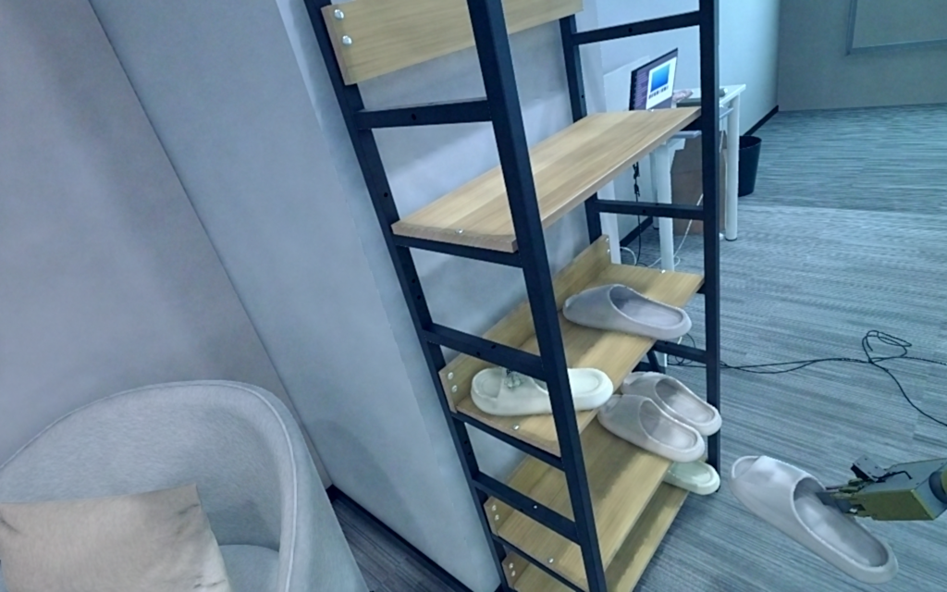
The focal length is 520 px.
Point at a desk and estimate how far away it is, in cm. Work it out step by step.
Location: (731, 152)
Edges: (732, 85), (732, 241)
Size in the image = 241 - 85 = 156 px
Real size ≈ 76.0 cm
Distance from the camera = focal length × real size / size in the image = 520 × 76.0 / 156 = 253.3 cm
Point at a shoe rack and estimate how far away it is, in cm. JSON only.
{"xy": [587, 538], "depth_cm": 88.8}
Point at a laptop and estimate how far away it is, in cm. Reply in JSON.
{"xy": [654, 87], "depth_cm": 197.5}
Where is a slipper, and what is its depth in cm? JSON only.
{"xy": [752, 479], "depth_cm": 91.0}
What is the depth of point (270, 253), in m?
1.10
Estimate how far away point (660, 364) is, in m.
1.91
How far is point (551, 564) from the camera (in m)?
1.05
